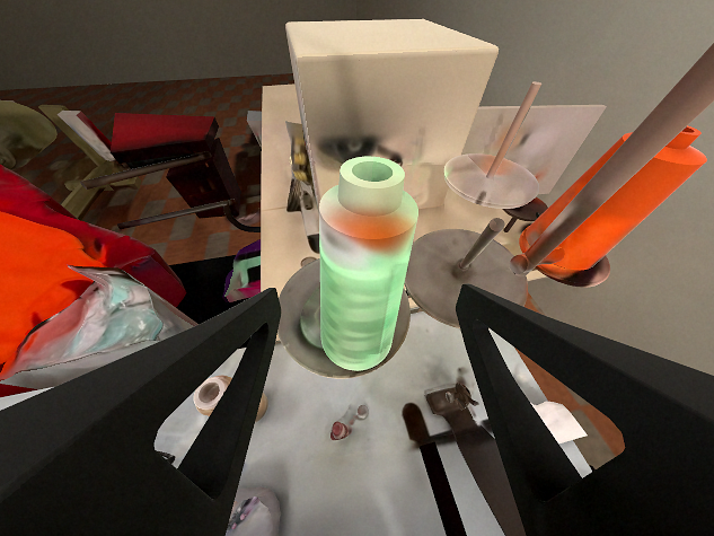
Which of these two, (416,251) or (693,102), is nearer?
(693,102)

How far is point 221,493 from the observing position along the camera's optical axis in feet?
0.206

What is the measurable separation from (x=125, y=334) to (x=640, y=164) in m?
0.678

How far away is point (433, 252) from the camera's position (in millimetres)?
229

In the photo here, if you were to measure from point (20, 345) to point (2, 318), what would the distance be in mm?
74

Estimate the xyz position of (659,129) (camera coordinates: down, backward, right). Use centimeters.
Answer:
(-5.7, -9.5, 12.6)

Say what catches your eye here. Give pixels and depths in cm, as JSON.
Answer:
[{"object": "light green thread cone", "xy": [350, 323], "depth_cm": 11.8}]

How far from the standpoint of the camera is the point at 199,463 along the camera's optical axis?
0.067 meters

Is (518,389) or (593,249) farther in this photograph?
(593,249)

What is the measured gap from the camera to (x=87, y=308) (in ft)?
1.512

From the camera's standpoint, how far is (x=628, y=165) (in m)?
0.109

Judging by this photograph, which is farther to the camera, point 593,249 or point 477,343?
point 593,249

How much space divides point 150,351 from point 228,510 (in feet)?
0.177

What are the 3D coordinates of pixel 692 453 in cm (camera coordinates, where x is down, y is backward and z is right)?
(2.5, -3.1, 4.6)

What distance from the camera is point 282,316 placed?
0.617ft

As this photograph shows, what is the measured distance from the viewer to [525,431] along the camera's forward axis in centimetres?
6.7

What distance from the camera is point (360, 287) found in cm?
9.7

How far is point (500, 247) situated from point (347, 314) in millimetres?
192
